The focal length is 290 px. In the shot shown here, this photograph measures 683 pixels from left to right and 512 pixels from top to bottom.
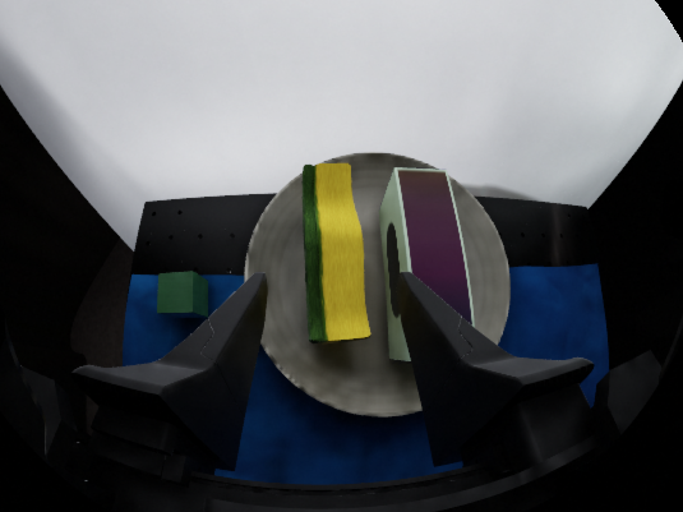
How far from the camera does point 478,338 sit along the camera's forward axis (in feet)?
0.250

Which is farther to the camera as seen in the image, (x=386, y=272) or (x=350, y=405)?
(x=386, y=272)

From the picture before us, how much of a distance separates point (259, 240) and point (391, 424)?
169mm

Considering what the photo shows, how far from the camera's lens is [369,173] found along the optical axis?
239 mm

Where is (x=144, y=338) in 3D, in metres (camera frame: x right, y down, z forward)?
(-0.162, 0.070, 0.193)

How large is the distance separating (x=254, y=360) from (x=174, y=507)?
0.201 ft

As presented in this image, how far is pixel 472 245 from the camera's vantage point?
22.8 cm

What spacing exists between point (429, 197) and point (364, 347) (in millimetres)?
113

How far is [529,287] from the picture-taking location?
226mm

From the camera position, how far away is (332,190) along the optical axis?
0.169m

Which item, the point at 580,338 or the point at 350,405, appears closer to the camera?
the point at 350,405

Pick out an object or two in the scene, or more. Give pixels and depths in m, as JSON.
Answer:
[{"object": "green cube", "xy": [175, 301], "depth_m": 0.176}, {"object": "yellow green sponge", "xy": [331, 226], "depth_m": 0.149}]

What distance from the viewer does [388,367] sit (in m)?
0.197

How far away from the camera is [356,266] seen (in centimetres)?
14.7

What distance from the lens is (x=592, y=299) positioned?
227 millimetres

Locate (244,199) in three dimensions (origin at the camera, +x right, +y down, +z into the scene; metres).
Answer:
(-0.084, -0.049, 0.239)

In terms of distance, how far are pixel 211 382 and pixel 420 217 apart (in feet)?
0.462

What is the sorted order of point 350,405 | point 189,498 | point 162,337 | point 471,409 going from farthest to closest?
1. point 162,337
2. point 350,405
3. point 471,409
4. point 189,498
